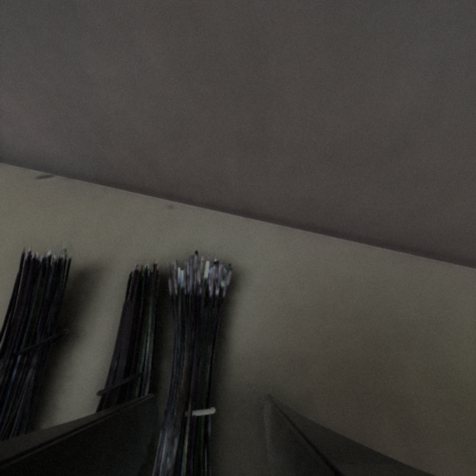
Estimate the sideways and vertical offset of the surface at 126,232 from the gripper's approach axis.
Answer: left 7.5 centimeters and up 5.3 centimeters
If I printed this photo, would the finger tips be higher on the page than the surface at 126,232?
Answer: no
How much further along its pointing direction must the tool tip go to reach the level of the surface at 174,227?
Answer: about 9.2 centimeters
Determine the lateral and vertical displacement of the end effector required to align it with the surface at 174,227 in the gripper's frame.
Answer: left 3.9 centimeters and up 5.7 centimeters
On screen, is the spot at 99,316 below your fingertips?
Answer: no
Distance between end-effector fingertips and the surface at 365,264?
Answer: about 12.7 centimeters
